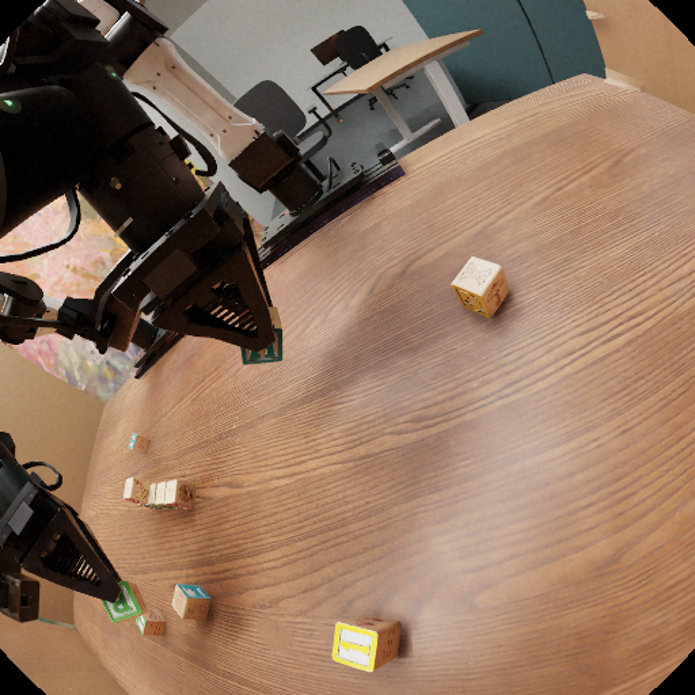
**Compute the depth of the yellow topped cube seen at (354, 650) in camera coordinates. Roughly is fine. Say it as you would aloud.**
Thirteen centimetres.

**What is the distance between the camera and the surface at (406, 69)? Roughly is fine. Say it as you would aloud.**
Ninety-seven centimetres.

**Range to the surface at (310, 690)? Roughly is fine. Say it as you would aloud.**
Fourteen centimetres.

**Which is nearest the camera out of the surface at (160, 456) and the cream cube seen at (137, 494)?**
The cream cube seen at (137, 494).

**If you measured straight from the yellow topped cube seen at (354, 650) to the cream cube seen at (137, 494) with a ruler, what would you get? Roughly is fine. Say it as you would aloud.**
Thirty-six centimetres.

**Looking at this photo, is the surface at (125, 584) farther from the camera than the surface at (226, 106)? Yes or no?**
No.

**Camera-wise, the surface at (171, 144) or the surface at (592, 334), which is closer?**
The surface at (171, 144).

